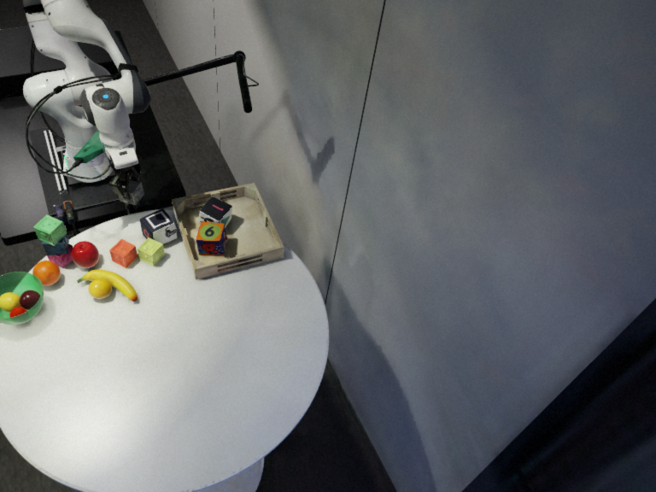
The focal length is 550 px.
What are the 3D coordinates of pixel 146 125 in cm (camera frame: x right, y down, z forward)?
(-71.7, -47.4, 218.7)

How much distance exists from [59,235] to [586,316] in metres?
1.362

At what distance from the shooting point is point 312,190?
2.312 meters

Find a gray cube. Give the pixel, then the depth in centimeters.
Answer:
[135,185], 167.3 centimeters

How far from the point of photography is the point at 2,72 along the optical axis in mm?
2148

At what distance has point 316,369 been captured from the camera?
4.975ft

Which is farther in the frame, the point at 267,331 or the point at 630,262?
the point at 267,331

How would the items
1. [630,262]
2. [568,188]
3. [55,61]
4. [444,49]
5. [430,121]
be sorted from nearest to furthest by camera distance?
[630,262]
[568,188]
[444,49]
[430,121]
[55,61]

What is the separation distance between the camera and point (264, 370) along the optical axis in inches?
58.96

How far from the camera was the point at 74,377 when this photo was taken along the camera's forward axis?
56.12 inches

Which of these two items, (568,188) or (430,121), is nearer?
(568,188)

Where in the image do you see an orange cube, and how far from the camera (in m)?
(126, 255), 1.636 m

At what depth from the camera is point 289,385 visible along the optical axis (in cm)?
147.7

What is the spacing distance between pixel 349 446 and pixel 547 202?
5.573ft

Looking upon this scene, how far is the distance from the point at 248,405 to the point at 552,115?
98.8cm

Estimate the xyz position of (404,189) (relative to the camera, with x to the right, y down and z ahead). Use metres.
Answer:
(0.225, -0.167, 1.628)

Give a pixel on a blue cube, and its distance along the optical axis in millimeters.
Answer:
(61, 244), 1575 millimeters

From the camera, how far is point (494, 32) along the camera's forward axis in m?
1.134

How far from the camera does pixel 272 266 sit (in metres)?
1.726

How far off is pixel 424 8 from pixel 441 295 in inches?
30.40

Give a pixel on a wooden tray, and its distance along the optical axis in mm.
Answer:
(257, 242), 1776 mm

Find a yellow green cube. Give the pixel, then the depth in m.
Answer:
(153, 250), 1.649 m
